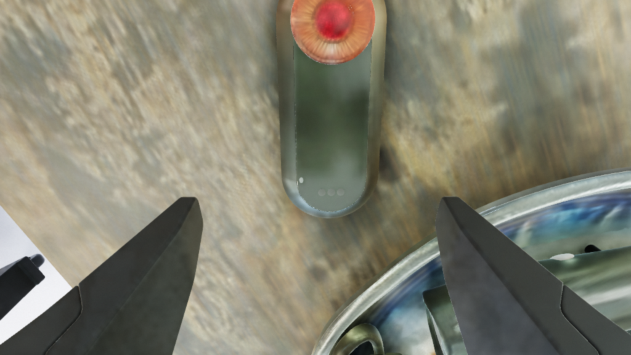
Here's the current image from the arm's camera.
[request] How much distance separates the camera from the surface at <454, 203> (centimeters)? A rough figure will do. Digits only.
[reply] 10
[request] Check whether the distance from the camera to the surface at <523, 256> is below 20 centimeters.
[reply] Yep
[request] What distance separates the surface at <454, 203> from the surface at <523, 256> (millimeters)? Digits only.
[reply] 22
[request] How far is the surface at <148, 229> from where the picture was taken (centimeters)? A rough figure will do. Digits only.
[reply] 9
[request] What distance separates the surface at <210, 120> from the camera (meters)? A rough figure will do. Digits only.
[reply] 0.17
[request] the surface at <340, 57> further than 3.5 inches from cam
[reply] Yep
